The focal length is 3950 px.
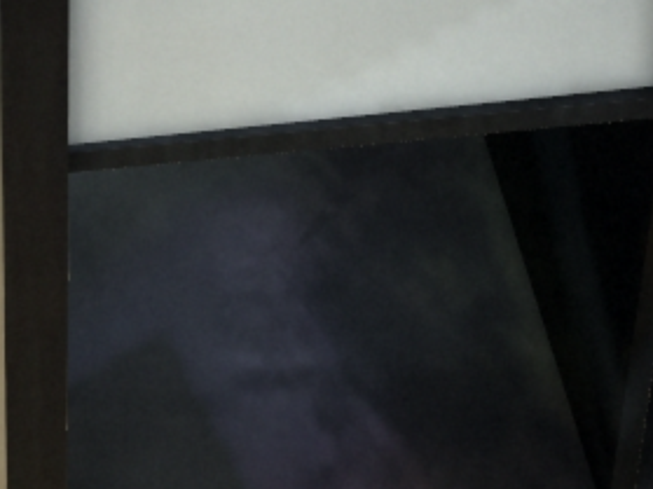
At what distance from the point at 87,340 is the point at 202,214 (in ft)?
0.455

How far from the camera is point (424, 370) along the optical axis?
99.68 inches

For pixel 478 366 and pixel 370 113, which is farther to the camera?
pixel 478 366

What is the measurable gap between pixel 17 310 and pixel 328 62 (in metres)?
0.231

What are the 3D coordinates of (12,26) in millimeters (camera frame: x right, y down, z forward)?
(-164, -114, 2063)

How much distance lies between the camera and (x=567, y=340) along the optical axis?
2504 mm

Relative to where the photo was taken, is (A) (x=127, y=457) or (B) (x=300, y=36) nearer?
(B) (x=300, y=36)

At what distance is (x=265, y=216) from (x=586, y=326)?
275mm

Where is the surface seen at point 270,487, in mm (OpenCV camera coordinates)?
(-35, 151, 2455)

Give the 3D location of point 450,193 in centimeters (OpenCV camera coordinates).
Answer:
(8.3, -3.5, 264.8)

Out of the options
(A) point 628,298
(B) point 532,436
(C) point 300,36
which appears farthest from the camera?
(B) point 532,436

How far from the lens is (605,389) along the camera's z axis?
241.8 cm

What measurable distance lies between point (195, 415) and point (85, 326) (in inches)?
4.08

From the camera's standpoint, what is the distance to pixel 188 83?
2.136m

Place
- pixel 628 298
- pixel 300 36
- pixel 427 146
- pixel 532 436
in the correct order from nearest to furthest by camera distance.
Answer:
pixel 300 36, pixel 628 298, pixel 532 436, pixel 427 146

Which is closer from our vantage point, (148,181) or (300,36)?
(300,36)

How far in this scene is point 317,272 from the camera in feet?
8.493

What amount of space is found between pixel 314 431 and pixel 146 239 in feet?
0.652

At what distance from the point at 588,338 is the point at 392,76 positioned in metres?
0.344

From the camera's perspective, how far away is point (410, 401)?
2513 millimetres

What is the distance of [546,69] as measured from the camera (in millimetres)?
2184

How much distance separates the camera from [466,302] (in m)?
2.577

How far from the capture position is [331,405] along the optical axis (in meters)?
2.506
